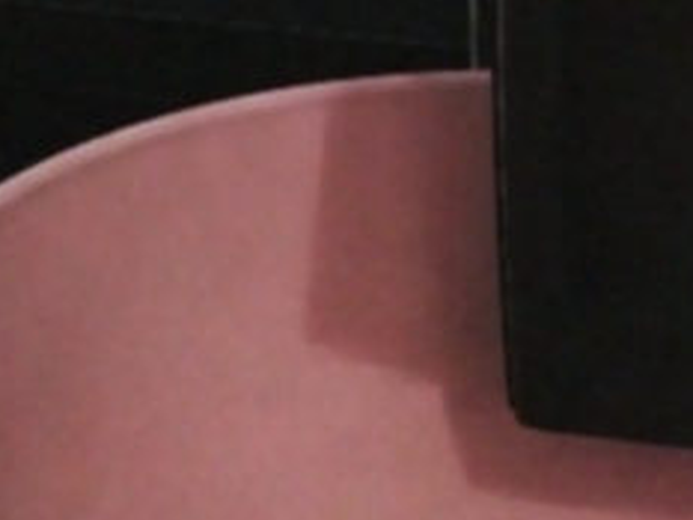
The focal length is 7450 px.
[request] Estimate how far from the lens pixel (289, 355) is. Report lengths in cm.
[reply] Approximately 57.4 cm.
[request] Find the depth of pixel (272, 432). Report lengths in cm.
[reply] 57.4 cm, roughly.
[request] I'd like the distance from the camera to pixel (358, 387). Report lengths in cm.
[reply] About 57.7 cm.
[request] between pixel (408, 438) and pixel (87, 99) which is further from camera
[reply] Pixel (87, 99) is further.
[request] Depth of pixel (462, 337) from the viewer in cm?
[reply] It's roughly 58.0 cm from the lens.
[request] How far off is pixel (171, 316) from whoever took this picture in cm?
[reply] Depth: 56.6 cm.
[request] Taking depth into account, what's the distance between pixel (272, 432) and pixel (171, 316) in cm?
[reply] My estimate is 1.4 cm.
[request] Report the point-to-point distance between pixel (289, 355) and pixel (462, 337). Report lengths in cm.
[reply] My estimate is 1.5 cm.
